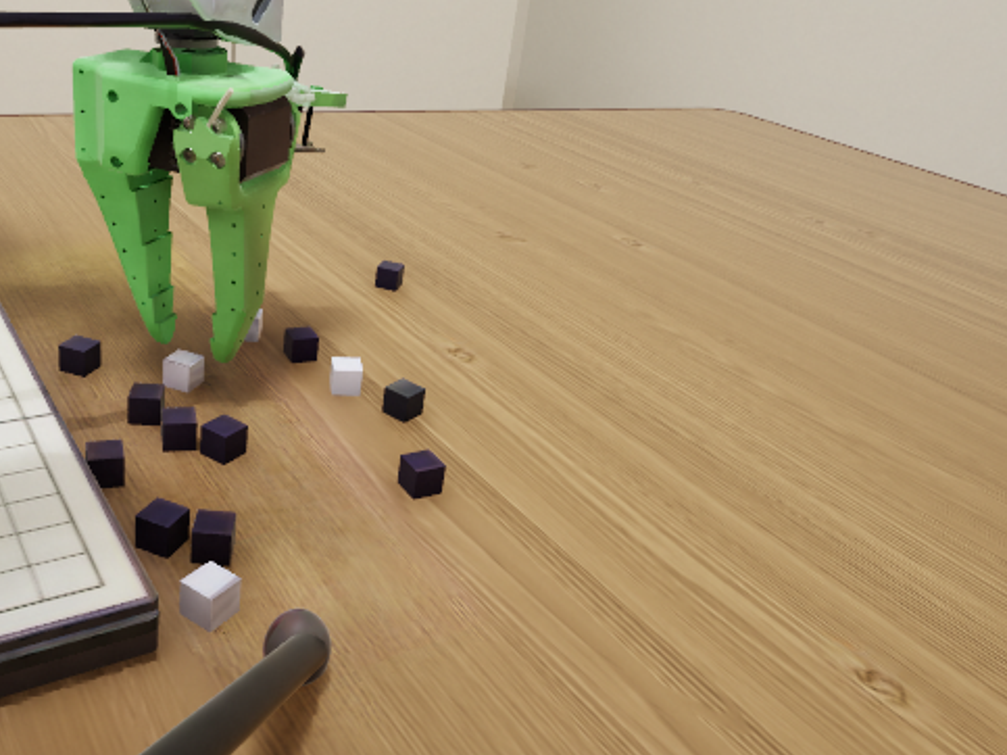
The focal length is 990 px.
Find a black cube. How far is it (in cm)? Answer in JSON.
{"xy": [222, 436], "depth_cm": 31.4}
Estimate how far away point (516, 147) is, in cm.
77.3
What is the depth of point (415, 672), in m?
0.243
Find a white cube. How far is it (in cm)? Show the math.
Location: (211, 595)
Opposite edges: (183, 579), (237, 613)
Size in the image = sqrt((237 - 183)^2 + (613 - 579)^2) = 64 px
True size ≈ 1.7 cm
Depth = focal length * true size / size in the image = 990 * 1.7 / 64 = 26.3 cm
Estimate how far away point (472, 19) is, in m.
1.602
